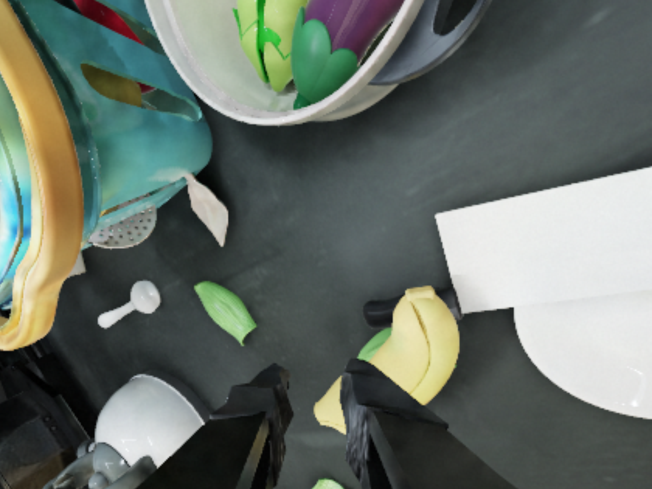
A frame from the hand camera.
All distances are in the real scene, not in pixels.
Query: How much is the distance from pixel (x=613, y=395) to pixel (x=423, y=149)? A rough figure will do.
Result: ~5 inches
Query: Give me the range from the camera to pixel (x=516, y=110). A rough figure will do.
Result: ~6 inches
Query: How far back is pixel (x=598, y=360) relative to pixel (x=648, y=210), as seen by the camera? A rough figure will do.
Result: ~1 inch
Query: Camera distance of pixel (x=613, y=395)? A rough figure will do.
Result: ~6 inches
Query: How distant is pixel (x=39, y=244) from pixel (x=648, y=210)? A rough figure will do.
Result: ~8 inches
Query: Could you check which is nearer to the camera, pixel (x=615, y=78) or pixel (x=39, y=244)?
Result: pixel (x=39, y=244)
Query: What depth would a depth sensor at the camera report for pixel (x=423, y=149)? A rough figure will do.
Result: ~7 inches
